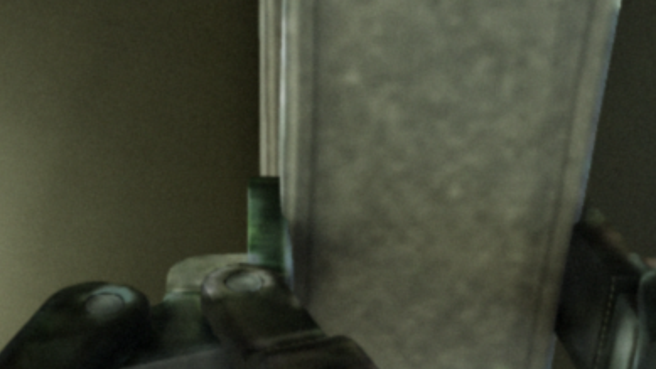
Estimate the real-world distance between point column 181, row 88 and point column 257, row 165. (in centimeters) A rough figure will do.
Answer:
3 centimeters
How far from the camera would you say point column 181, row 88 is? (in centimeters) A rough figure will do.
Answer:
22 centimeters
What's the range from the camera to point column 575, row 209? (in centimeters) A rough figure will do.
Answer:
15 centimeters
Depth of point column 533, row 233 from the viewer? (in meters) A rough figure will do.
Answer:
0.15 meters
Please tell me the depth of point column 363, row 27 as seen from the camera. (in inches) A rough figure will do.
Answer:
5 inches
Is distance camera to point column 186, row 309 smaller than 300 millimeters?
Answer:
yes
